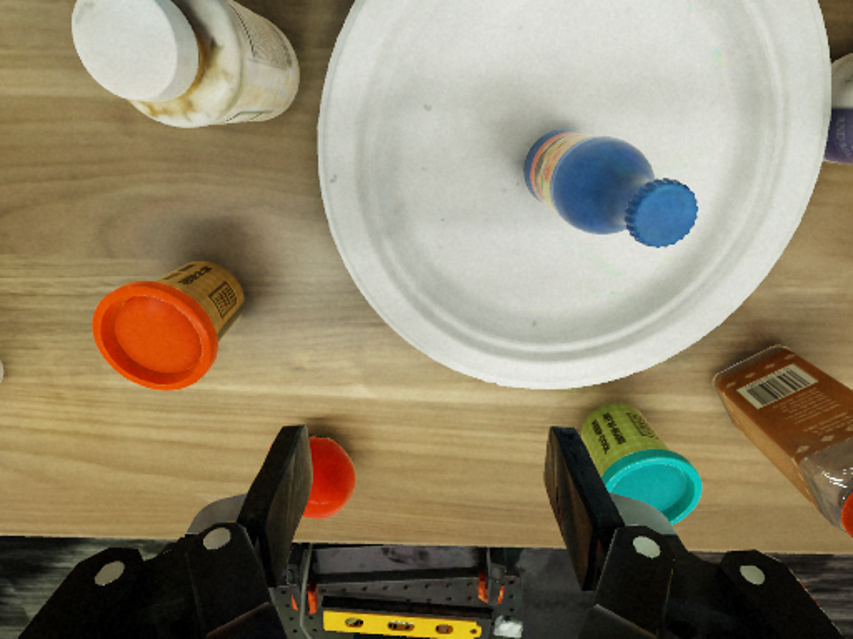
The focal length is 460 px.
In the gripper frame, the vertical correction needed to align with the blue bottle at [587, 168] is 7.8 cm up.
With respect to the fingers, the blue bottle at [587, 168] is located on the right.
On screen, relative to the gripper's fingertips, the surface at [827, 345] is higher.
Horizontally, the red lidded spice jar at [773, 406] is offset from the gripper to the right.
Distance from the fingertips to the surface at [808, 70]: 20.6 cm.
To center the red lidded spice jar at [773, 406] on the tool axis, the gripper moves 17.0 cm right and 3.8 cm down.
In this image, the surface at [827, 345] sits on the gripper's right.
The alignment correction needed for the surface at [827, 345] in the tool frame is 22.4 cm right and 2.5 cm down.
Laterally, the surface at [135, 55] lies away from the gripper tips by 7.5 cm left.
